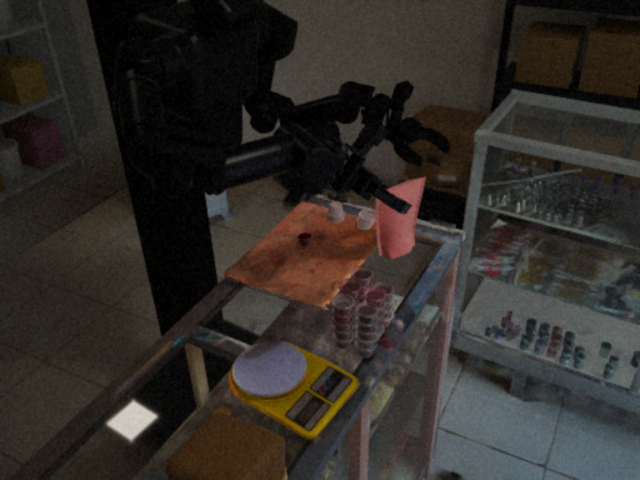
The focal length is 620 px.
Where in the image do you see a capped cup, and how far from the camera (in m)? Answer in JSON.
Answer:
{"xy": [379, 296], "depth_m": 1.239}

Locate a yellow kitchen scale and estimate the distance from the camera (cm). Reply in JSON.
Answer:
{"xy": [300, 390], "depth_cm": 116.2}

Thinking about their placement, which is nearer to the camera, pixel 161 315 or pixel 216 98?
pixel 216 98

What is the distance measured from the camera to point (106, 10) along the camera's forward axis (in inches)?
59.24

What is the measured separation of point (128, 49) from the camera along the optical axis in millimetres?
1260

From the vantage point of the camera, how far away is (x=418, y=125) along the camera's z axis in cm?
170.7

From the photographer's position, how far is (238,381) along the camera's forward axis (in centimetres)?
116.5

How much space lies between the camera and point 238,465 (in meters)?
0.908

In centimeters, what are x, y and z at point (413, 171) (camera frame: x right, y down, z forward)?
(50.6, -37.0, 336.2)

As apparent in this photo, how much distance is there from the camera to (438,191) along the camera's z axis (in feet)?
10.919

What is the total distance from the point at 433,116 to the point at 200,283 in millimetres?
1773

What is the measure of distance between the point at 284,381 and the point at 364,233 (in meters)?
0.573

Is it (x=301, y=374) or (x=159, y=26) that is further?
(x=159, y=26)

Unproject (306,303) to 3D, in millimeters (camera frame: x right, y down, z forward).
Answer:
(-30, 143, 1400)

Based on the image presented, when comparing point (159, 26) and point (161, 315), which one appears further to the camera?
point (161, 315)

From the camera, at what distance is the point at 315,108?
1784mm

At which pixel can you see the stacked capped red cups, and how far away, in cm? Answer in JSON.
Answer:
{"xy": [345, 331], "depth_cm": 125.9}

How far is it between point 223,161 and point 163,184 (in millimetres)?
128

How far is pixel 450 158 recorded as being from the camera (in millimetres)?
3215

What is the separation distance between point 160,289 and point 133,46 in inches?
36.64
